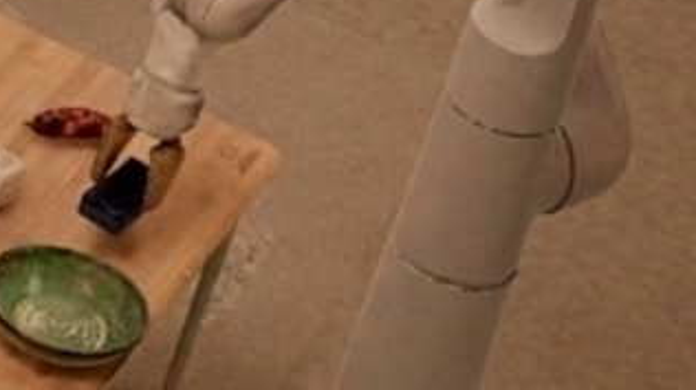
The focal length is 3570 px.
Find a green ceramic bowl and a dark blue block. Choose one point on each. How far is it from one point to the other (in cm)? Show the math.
Green ceramic bowl: pixel (53, 296), depth ~ 430.8 cm
Dark blue block: pixel (111, 199), depth ~ 438.4 cm
Difference across the image ~ 13.3 cm
Depth difference = 438.4 - 430.8 = 7.6 cm
Total distance = sqrt(difference across the image**2 + depth difference**2) = sqrt(13.3**2 + 7.6**2) = 15.3 cm
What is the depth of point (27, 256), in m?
4.308
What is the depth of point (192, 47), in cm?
431.2
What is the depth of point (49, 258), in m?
4.321
